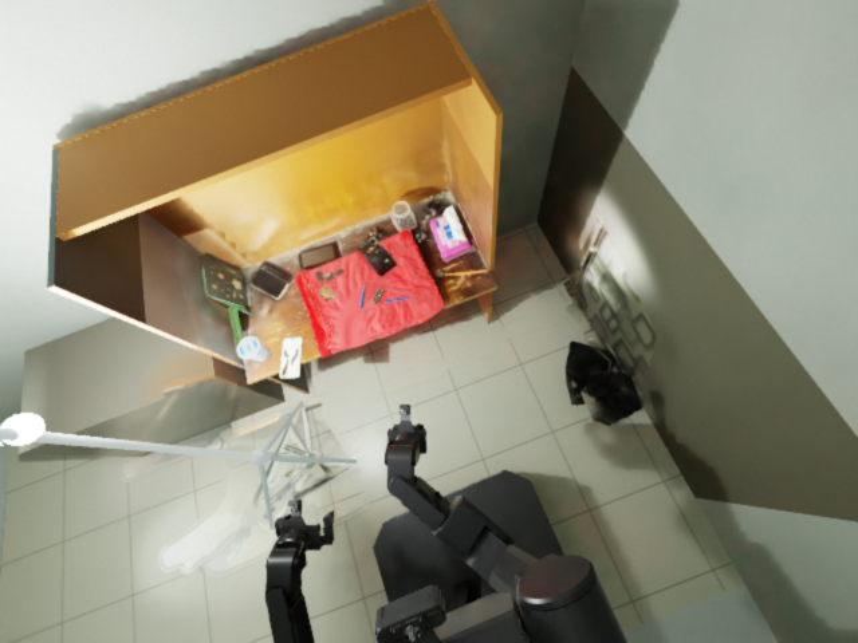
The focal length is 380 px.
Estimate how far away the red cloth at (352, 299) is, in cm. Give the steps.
Physical size ≈ 44.8 cm
Edges: (309, 317), (428, 270)
Size in pixels = sqrt((428 - 309)^2 + (317 - 270)^2) = 128 px
Distance from the camera = focal length * physical size / size in pixels = 380 * 44.8 / 128 = 133.0 cm
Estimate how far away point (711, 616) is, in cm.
136.7
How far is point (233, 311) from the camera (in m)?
1.40
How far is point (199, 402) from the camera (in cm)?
150.1
